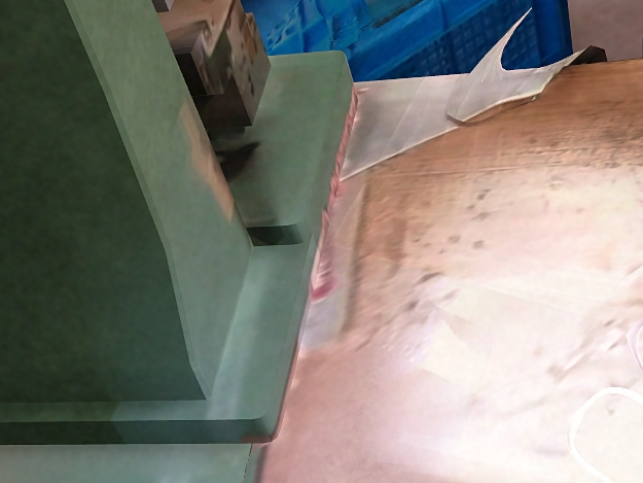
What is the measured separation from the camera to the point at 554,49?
1422 mm

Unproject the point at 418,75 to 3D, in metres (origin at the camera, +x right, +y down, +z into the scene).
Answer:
(0.103, -0.177, 1.322)

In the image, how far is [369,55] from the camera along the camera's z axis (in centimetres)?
126.9

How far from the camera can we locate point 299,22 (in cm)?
179.4

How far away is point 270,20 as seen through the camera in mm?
1764

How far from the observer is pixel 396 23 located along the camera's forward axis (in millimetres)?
1267

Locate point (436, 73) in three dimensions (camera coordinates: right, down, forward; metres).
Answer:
(0.124, -0.181, 1.336)

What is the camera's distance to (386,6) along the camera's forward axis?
5.904 feet

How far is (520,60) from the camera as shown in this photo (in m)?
1.399

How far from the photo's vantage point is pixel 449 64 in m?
1.339

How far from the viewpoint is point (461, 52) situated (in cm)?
134.0
